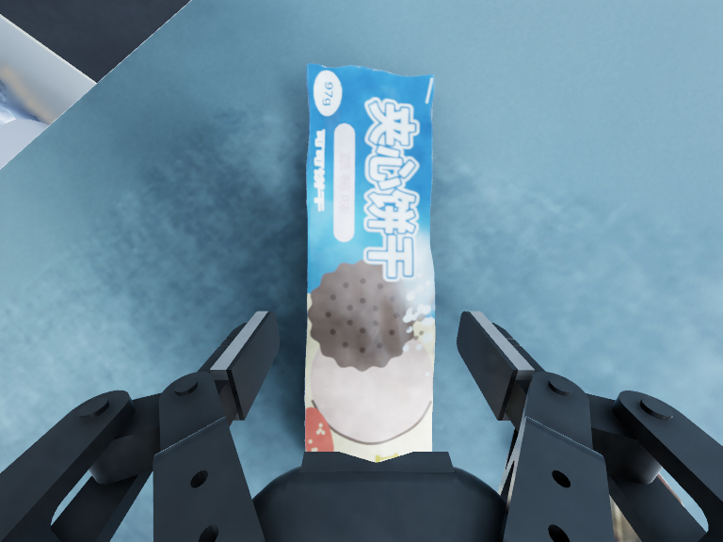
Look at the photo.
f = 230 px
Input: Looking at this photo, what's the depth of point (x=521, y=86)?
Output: ~14.1 centimeters
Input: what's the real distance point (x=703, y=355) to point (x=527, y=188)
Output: ~14.9 centimeters
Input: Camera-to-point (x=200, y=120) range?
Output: ~14.0 centimeters
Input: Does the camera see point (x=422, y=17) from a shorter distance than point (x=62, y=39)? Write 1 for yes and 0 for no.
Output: 1
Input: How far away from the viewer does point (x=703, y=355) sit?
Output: ~14.1 centimeters
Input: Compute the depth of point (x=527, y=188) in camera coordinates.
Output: ~14.1 centimeters
